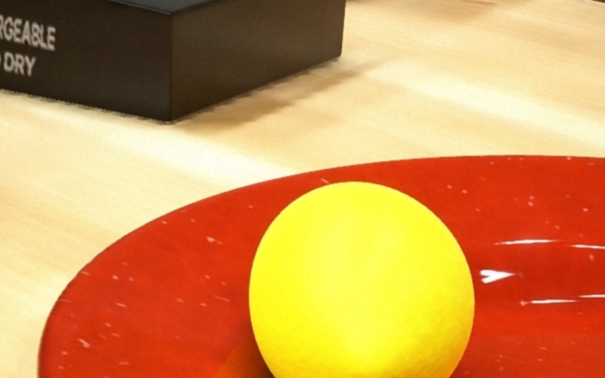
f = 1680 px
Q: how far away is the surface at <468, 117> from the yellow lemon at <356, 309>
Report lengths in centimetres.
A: 27.4 cm.
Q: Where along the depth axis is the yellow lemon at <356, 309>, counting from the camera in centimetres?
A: 30.8 cm.
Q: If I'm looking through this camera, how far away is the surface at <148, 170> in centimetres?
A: 49.8 cm.
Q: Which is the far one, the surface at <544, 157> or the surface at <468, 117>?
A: The surface at <468, 117>.
